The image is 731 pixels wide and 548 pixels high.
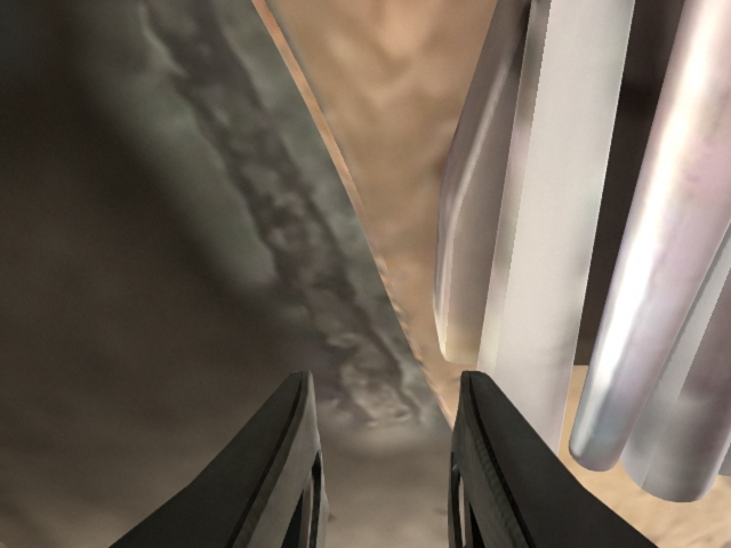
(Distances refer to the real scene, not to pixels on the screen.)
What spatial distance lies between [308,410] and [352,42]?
79 millimetres

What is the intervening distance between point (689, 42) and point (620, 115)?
2.1cm

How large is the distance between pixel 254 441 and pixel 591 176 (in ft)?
0.24

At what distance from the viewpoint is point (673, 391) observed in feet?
0.48

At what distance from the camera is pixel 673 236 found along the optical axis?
11.8 cm

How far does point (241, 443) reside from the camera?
0.250 feet

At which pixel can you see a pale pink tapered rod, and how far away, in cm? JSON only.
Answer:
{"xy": [648, 293], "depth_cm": 12.8}

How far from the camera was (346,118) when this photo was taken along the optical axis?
0.464 ft

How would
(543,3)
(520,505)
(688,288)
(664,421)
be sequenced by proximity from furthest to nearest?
1. (664,421)
2. (688,288)
3. (543,3)
4. (520,505)

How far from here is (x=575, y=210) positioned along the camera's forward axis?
0.11 m

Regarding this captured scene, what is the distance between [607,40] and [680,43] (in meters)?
0.02

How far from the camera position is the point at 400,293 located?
0.561 feet

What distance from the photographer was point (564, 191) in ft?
0.36

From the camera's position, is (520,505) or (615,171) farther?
(615,171)

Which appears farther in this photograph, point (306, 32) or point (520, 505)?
point (306, 32)

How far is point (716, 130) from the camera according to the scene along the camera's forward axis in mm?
104

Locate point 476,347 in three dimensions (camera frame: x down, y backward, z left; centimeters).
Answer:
(1.8, -15.7, -2.7)

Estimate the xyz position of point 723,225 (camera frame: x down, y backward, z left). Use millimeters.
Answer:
(-9, -117, -66)
